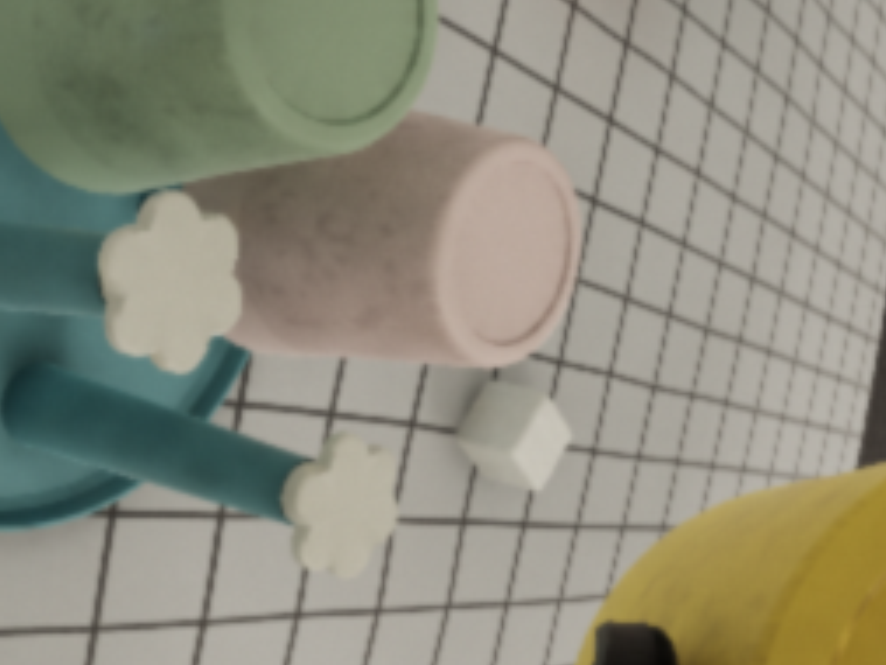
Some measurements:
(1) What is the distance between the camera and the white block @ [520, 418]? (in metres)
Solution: 0.480
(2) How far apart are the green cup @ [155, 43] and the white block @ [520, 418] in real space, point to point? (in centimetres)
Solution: 29.7
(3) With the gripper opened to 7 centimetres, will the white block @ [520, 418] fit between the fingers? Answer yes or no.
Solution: Yes.
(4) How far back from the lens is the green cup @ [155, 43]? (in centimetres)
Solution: 20.2
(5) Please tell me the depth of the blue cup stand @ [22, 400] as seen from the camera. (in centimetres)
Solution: 31.1
